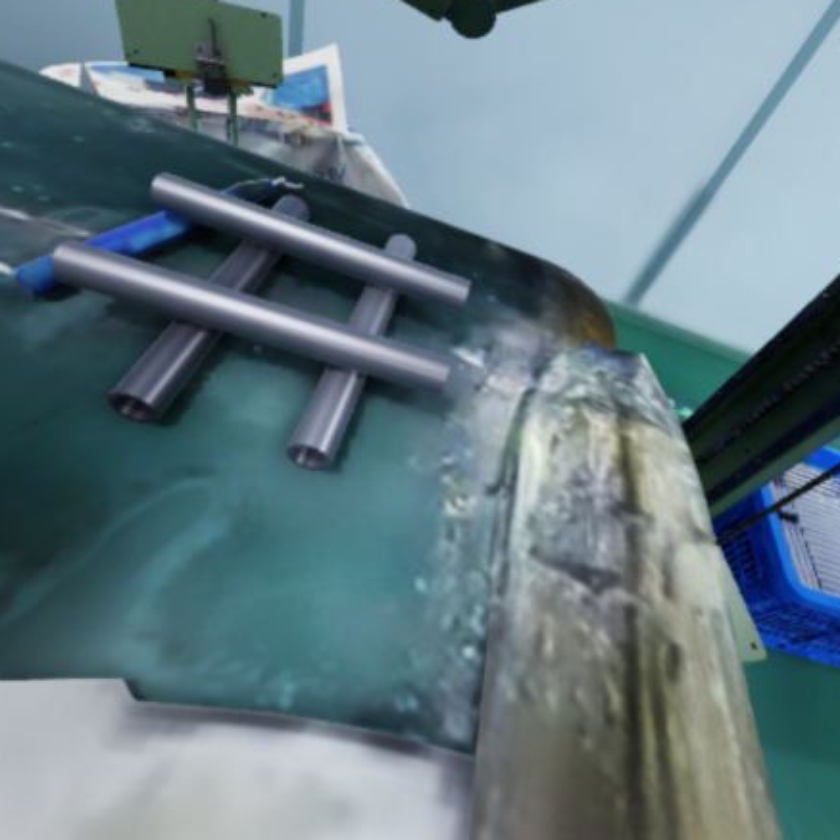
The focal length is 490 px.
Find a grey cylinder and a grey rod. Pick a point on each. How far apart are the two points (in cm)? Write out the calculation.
Grey cylinder: pixel (329, 429), depth ≈ 17.1 cm
Grey rod: pixel (356, 348), depth ≈ 18.0 cm
Difference across the image ≈ 3.0 cm
Depth difference = 18.0 − 17.1 = 0.9 cm
Total distance = √(difference across the image² + depth difference²) = √(3.0² + 0.9²) = 3.1 cm
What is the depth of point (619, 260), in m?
1.656
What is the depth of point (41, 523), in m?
0.138
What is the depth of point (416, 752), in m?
0.129
